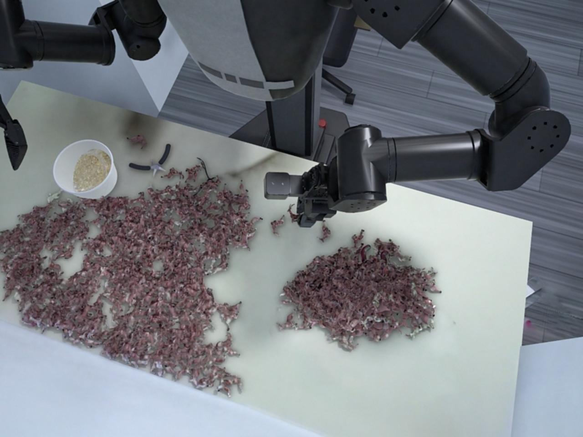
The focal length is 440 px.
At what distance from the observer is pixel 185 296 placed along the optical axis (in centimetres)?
101.3

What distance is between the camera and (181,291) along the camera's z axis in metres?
1.016

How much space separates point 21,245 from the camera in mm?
1074

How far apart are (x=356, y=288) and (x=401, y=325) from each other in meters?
0.136

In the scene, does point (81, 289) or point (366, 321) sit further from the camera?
point (81, 289)

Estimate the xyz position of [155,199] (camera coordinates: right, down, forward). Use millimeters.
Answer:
(-340, -47, 1104)

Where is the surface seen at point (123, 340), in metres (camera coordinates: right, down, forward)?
(-0.373, 0.271, 0.984)

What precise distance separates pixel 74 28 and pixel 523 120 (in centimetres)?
84.0

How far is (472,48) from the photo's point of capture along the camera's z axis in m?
0.621

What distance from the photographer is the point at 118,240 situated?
1.059 m

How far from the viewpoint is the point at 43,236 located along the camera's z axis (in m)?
1.078

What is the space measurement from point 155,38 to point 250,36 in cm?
37.6

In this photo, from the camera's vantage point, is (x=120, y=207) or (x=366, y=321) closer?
(x=366, y=321)

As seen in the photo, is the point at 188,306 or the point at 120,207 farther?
the point at 120,207

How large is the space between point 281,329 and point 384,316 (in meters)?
0.230

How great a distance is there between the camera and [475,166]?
68.7 centimetres

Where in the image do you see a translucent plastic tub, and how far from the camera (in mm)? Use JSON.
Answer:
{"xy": [66, 158], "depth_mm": 1104}

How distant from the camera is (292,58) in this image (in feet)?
2.394
